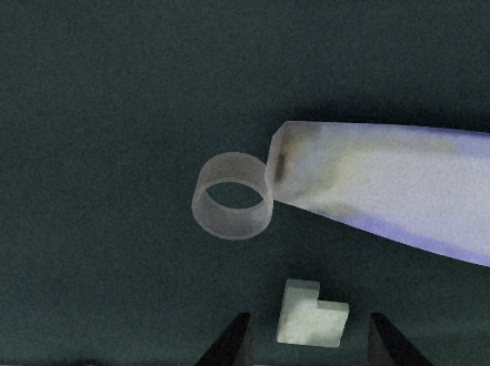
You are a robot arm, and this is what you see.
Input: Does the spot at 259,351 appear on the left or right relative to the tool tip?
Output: left
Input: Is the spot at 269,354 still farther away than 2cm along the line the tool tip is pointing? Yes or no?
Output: No
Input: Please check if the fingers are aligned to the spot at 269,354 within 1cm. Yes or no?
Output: No
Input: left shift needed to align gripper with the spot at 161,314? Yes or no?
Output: Yes
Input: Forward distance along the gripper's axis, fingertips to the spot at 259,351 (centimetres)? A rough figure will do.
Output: 1
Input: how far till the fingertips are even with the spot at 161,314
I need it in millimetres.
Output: 7
